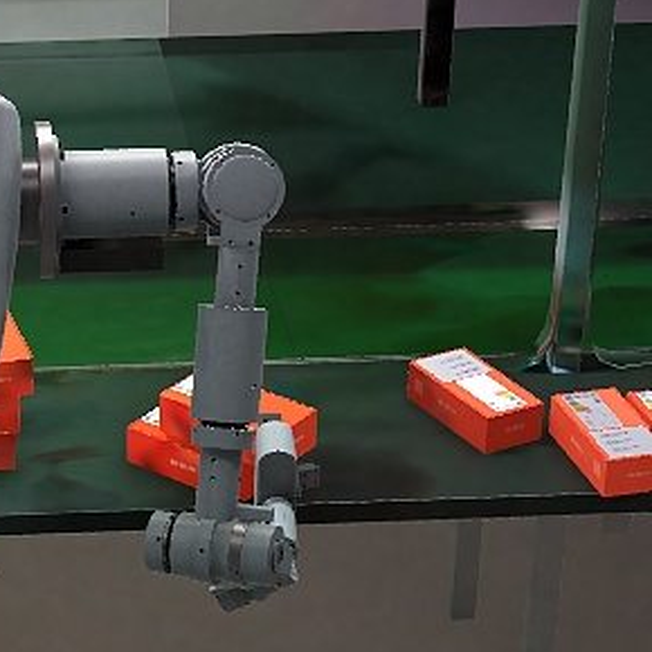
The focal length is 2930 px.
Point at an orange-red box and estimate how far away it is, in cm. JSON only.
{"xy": [444, 385], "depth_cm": 392.5}
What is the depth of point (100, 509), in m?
3.76
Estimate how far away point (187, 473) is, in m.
3.81
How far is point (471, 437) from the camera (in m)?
3.89
